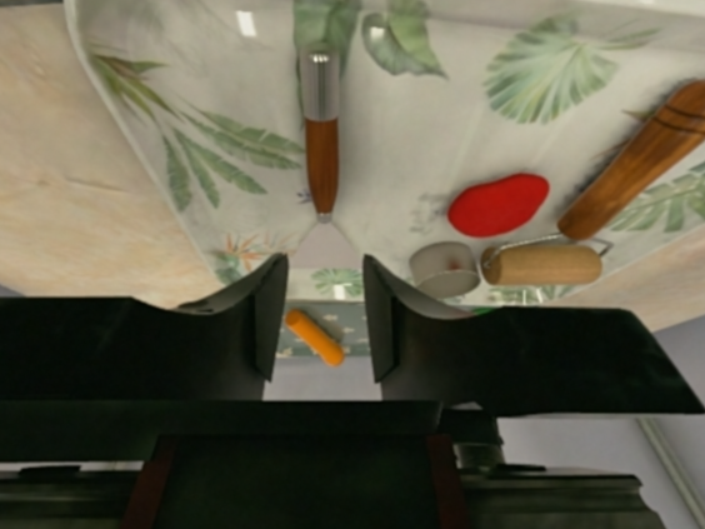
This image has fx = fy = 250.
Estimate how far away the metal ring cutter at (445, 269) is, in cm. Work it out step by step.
True size ≈ 6.5 cm
Opposite edges: (412, 278), (475, 262)
Size in the image = sqrt((475 - 412)^2 + (278 - 262)^2) = 65 px
Distance from the camera = focal length * true size / size in the image = 250 * 6.5 / 65 = 25.0 cm
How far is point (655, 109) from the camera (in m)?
0.157
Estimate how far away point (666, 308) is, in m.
0.423
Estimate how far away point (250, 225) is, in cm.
24.4
